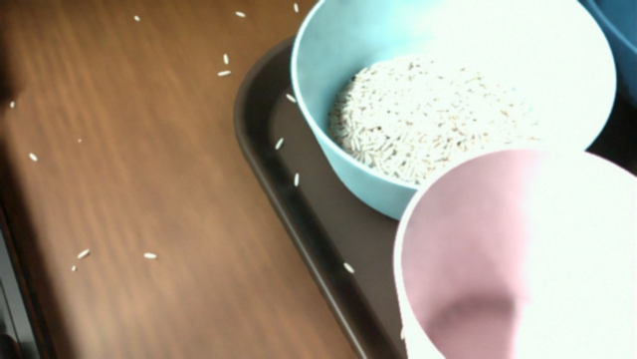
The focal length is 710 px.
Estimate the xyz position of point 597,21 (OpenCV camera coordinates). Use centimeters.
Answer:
(10.7, -6.1, 27.4)

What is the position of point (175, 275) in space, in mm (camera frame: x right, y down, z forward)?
(-56, 38, 281)

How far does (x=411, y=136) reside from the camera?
28.7 centimetres

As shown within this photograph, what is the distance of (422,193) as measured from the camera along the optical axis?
0.191 m

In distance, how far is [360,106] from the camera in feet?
0.995

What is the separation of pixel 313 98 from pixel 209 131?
0.190ft

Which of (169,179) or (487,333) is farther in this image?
(169,179)

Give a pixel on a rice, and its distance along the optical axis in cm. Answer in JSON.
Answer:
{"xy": [409, 67], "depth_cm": 32.0}

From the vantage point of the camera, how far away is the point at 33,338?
0.248m

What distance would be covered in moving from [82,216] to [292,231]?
94 millimetres

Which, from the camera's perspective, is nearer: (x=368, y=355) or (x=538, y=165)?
(x=538, y=165)

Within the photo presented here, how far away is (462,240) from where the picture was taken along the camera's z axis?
22.7 cm

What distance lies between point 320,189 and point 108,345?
0.334ft

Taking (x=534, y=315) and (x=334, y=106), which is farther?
(x=334, y=106)

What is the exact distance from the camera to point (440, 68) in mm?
319

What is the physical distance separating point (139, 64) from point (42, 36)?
5.6cm

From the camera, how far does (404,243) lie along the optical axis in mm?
187

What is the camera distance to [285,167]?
30.1cm
